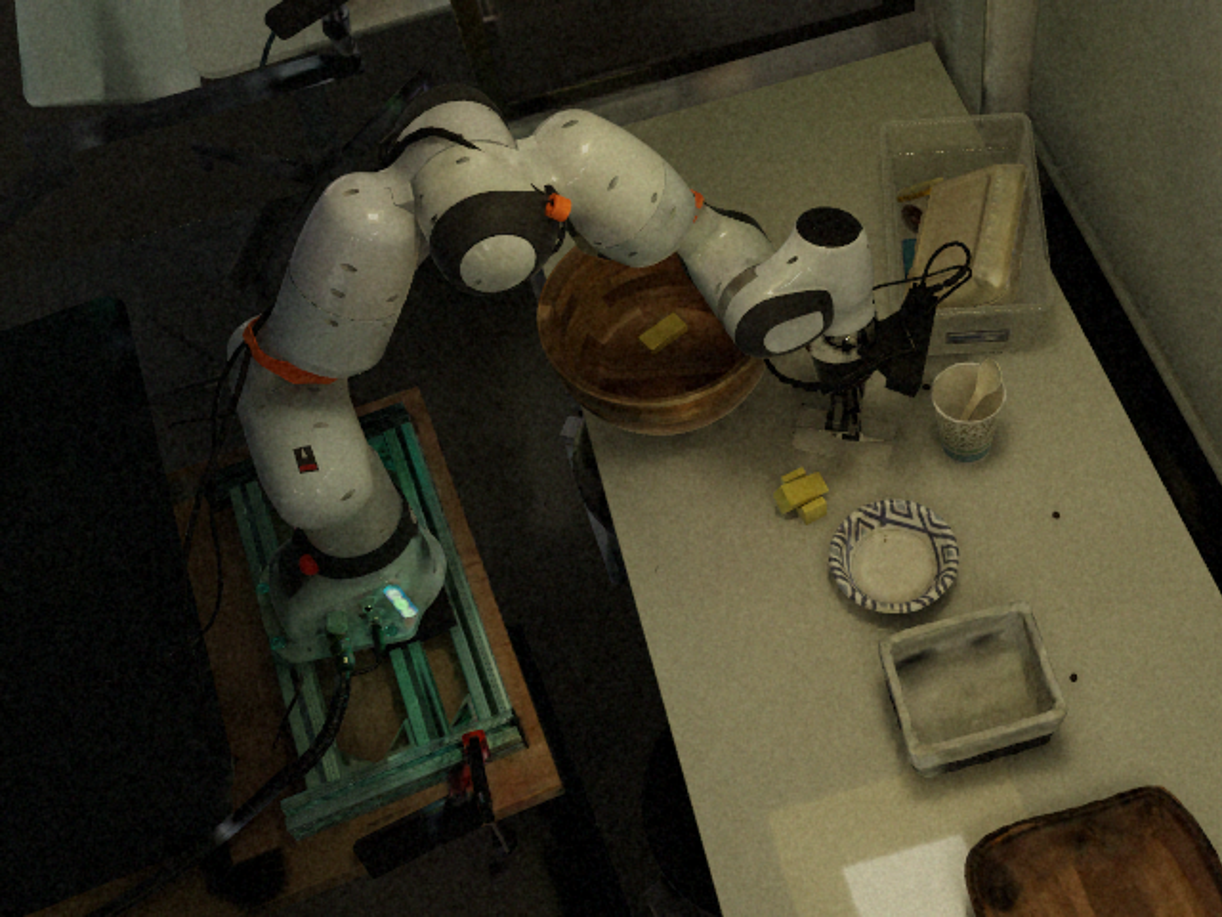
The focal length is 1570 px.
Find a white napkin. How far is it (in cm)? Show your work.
Location: (869, 451)
Endpoints: (790, 426), (893, 446)
Apparent size = √((893 - 790)² + (446 - 426)²) = 105 px
Actual size ≈ 13.2 cm
Depth = focal length · actual size / apparent size = 1570 · 13.2 / 105 = 197.4 cm
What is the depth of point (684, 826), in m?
2.087
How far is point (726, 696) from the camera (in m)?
1.806
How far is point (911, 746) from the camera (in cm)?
165.6
